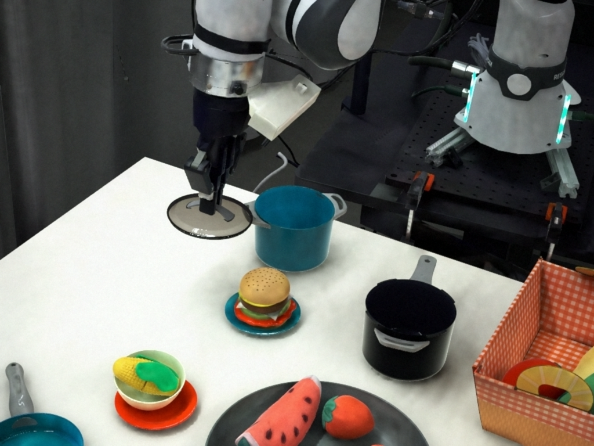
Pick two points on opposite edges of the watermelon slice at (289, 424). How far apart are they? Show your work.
True size ≈ 5.1 cm
Edges: (271, 405), (303, 438)
Size in the image = √((303 - 271)² + (438 - 405)²) = 46 px
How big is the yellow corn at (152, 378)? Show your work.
True size ≈ 7.7 cm
Edges: (116, 360), (176, 390)
Size in the image = √((176 - 116)² + (390 - 360)²) = 67 px
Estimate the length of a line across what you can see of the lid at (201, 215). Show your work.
True size ≈ 11.3 cm
Edges: (166, 213), (252, 220)
Size in the image = √((252 - 166)² + (220 - 213)²) = 86 px
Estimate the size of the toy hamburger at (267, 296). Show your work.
True size ≈ 7.9 cm
Edges: (260, 328), (274, 268)
Size in the image = √((274 - 260)² + (328 - 268)²) = 62 px
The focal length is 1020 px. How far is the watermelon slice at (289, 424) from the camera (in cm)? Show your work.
Depth = focal length × true size / size in the image = 1020 × 5.1 / 46 = 113.1 cm
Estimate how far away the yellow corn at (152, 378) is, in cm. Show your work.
Depth = focal length × true size / size in the image = 1020 × 7.7 / 67 = 117.2 cm
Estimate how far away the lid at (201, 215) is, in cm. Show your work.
Depth = focal length × true size / size in the image = 1020 × 11.3 / 86 = 134.0 cm
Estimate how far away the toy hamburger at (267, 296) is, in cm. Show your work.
Depth = focal length × true size / size in the image = 1020 × 7.9 / 62 = 130.0 cm
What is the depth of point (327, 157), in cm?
164.2
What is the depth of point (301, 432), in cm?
113.0
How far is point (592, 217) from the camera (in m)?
1.548
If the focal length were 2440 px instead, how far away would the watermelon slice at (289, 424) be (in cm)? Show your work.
Depth = focal length × true size / size in the image = 2440 × 5.1 / 46 = 270.5 cm
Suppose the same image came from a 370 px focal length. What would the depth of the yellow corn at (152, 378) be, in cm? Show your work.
Depth = focal length × true size / size in the image = 370 × 7.7 / 67 = 42.5 cm
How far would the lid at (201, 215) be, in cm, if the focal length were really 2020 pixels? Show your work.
Depth = focal length × true size / size in the image = 2020 × 11.3 / 86 = 265.4 cm
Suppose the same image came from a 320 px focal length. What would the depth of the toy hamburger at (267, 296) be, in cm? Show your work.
Depth = focal length × true size / size in the image = 320 × 7.9 / 62 = 40.8 cm
